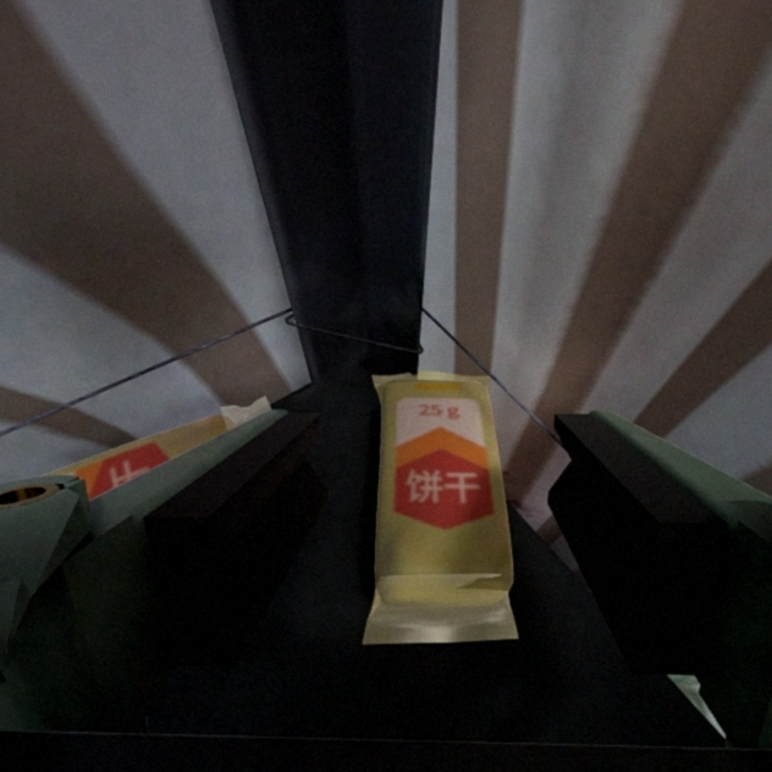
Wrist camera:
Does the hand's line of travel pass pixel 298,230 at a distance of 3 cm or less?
No
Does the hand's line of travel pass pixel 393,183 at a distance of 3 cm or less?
No
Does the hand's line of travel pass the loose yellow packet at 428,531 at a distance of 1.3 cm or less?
No
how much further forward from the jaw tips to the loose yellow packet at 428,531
About 0.9 cm
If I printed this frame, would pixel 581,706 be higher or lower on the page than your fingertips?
Lower
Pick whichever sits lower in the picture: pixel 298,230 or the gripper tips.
The gripper tips
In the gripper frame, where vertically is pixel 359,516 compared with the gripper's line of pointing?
Down by 3.4 cm
